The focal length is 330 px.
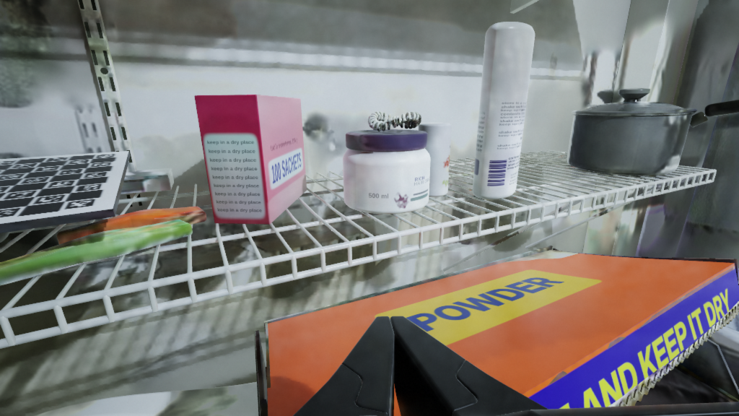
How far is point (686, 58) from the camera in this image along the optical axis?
42.65 inches

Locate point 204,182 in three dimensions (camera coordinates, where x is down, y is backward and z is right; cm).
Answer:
(-4.2, -53.7, -27.0)

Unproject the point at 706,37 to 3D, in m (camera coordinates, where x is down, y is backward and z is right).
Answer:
(-0.574, -1.106, 1.139)

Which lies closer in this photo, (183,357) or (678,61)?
(183,357)

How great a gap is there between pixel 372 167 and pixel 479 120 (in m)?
0.16

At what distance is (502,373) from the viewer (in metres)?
0.12

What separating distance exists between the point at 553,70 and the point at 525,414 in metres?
0.98

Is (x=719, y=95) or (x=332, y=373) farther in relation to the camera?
(x=719, y=95)

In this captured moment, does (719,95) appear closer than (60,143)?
No

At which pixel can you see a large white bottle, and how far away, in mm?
[494,184], 409 mm

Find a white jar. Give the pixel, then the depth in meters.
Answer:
(390, 191), 0.355 meters

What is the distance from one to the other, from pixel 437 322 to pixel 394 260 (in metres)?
0.57

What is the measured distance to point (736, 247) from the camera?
2.957 feet

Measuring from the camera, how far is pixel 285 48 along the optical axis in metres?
0.54

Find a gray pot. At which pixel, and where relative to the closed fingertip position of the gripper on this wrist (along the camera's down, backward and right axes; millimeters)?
(652, 151), offset (-130, -422, 448)

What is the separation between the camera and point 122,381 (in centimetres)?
56.0

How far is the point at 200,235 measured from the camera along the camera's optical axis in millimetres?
555

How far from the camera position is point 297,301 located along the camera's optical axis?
0.67 m

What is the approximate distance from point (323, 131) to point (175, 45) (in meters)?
0.25

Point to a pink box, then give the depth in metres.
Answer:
(264,129), 0.321 metres

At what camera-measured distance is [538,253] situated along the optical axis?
322 mm
